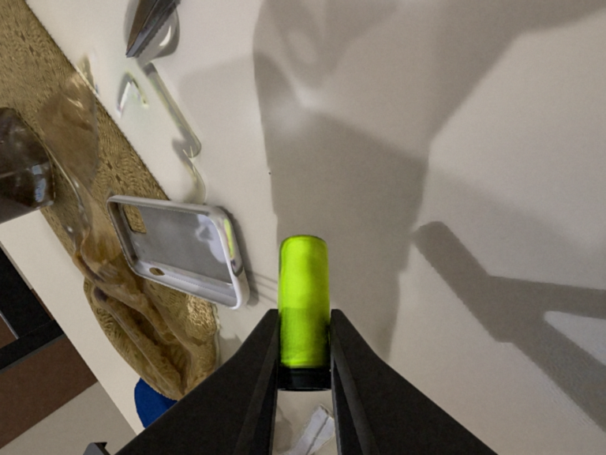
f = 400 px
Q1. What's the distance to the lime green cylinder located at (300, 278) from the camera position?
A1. Roughly 5.0 inches from the viewpoint.

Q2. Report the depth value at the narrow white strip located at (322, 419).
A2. Roughly 10.7 inches.

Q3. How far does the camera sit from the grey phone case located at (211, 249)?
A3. It's about 10.6 inches away.

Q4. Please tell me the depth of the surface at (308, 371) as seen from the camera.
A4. 4.5 inches or so.

